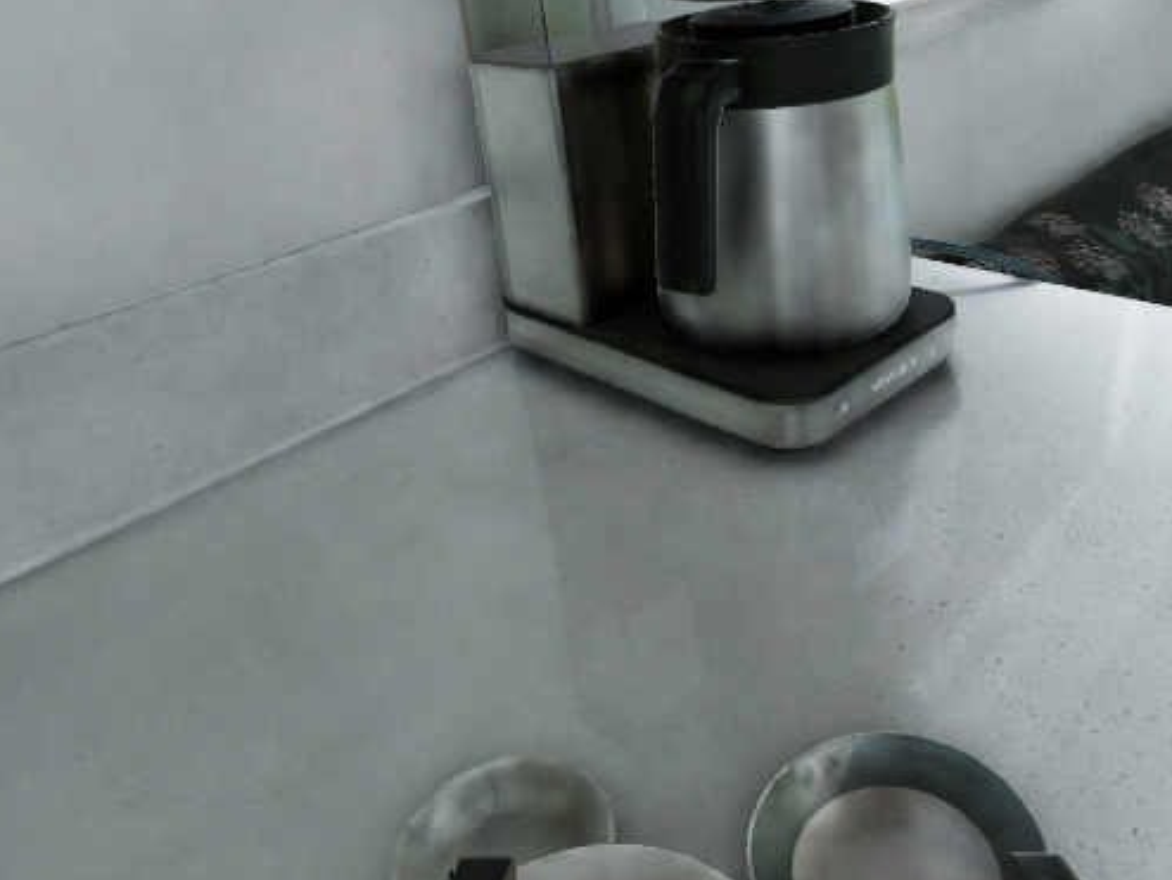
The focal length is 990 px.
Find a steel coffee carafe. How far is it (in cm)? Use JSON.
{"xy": [746, 231], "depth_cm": 52.1}
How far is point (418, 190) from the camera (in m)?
0.623
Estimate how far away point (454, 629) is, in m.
0.428
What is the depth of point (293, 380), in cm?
57.0
